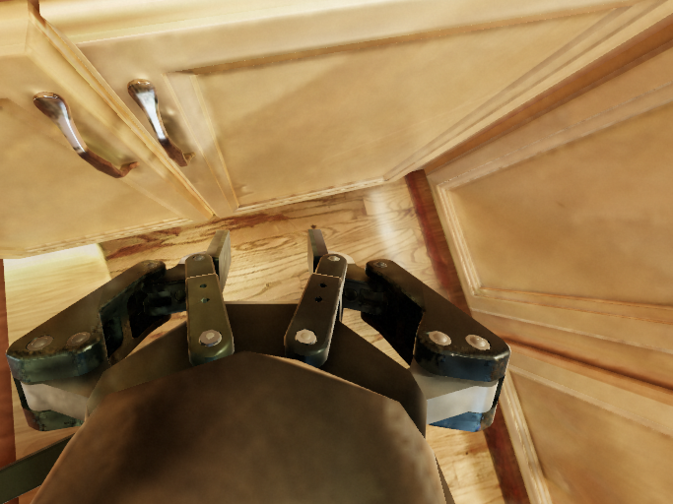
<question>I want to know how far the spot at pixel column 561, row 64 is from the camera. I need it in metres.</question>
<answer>0.318 m</answer>
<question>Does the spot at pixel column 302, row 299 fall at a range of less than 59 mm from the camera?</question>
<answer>No</answer>
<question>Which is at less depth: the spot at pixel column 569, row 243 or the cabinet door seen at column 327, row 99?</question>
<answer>The cabinet door seen at column 327, row 99</answer>
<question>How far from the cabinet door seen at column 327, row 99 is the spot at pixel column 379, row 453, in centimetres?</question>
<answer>26.8 cm</answer>
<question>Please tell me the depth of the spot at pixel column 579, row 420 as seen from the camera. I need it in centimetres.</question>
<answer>62.1 cm</answer>
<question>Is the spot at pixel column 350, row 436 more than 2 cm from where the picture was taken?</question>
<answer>Yes</answer>
